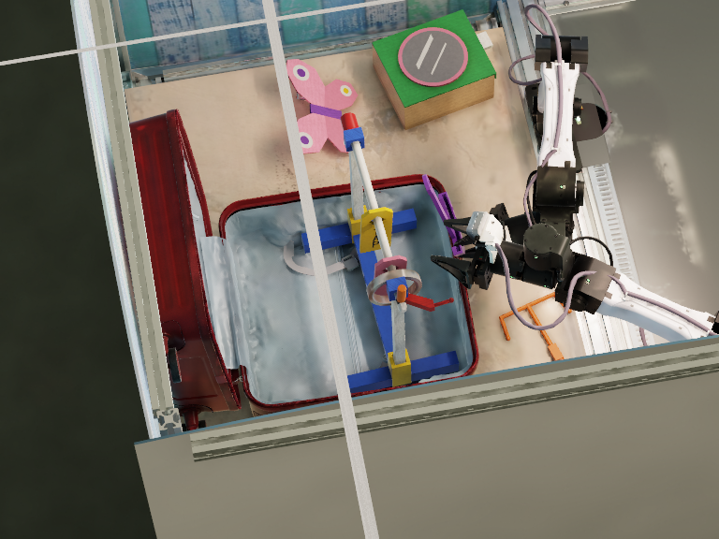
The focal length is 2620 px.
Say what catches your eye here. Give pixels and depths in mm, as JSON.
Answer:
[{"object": "rail", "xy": [355, 145], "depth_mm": 4467}, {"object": "mirror", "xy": [436, 51], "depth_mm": 4880}, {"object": "pole", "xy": [394, 284], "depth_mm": 4325}, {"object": "shoe box", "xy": [418, 111], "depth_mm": 4865}]

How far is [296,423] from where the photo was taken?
359.2 cm

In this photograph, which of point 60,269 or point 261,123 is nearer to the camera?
point 261,123

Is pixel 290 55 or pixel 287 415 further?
pixel 290 55

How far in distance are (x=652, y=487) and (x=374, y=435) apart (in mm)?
564

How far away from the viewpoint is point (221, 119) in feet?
16.161

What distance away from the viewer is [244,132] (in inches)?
193.33

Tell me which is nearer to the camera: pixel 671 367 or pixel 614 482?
pixel 671 367

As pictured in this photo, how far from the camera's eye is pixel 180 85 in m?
4.965

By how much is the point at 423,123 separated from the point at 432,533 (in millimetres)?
1078

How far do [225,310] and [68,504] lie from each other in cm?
97.0

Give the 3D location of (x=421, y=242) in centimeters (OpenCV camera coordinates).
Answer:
(11.4, -4.9, 477.9)

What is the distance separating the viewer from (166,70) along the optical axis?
4.998m

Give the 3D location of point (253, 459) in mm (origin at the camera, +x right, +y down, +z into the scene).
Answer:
(-151, 270, 3707)

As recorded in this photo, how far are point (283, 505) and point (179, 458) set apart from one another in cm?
27.3

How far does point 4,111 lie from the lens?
19.181 ft

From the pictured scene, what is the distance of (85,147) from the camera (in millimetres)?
5796

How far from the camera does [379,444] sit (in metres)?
3.748
